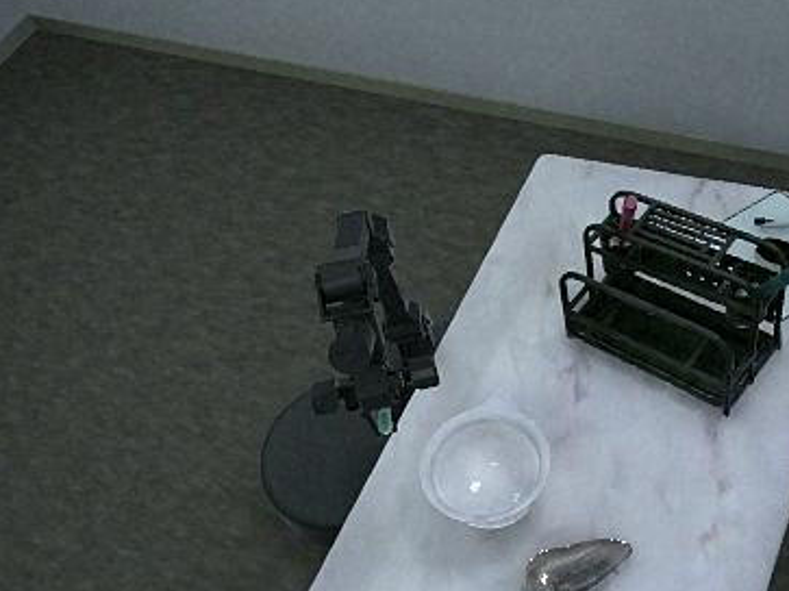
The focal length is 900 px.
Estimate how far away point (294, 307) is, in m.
2.911
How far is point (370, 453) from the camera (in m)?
2.293
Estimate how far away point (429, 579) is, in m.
1.544
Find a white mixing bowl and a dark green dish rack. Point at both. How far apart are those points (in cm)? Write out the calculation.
White mixing bowl: at (503, 476), depth ≈ 160.8 cm
Dark green dish rack: at (672, 348), depth ≈ 167.6 cm
Offset in the image plane ≈ 39.6 cm
Depth offset = 167.6 - 160.8 = 6.8 cm
Distance = √(offset in the image plane² + depth offset²) = √(39.6² + 6.8²) = 40.2 cm
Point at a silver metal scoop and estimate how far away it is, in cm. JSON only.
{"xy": [555, 574], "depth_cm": 149.9}
